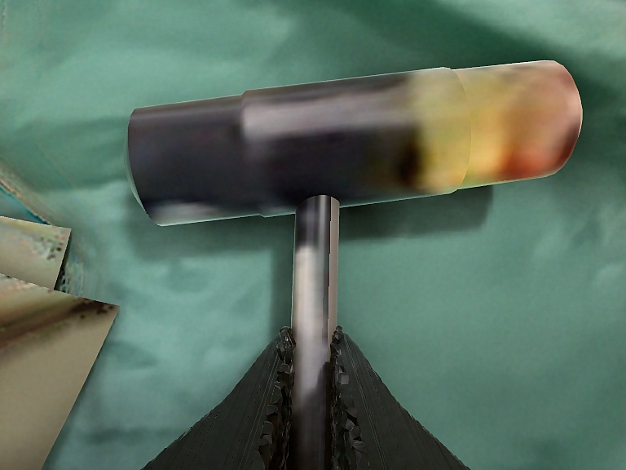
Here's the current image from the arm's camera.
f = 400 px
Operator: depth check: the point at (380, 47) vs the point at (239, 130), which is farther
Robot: the point at (380, 47)
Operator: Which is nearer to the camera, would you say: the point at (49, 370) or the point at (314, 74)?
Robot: the point at (49, 370)
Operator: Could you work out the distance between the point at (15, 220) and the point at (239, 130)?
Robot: 0.067 metres
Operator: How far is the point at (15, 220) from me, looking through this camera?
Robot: 0.103 metres
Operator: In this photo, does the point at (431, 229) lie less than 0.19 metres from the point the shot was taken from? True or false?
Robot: true
